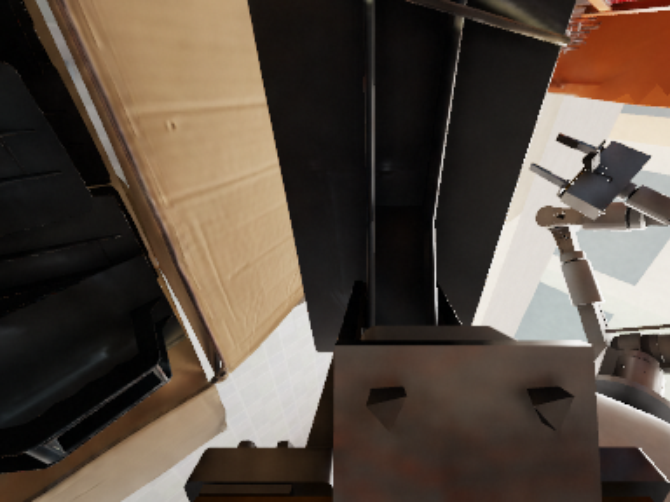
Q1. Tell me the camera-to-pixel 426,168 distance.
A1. 0.109 meters.

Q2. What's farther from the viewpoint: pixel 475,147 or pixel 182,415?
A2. Pixel 182,415.

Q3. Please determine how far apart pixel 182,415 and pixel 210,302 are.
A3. 0.129 meters.

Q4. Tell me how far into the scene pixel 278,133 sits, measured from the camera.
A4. 0.110 meters.

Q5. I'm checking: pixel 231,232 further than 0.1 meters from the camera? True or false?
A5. True.

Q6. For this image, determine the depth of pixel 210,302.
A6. 0.226 meters.

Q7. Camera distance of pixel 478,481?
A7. 0.025 meters.

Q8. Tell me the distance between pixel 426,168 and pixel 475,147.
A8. 0.021 meters.

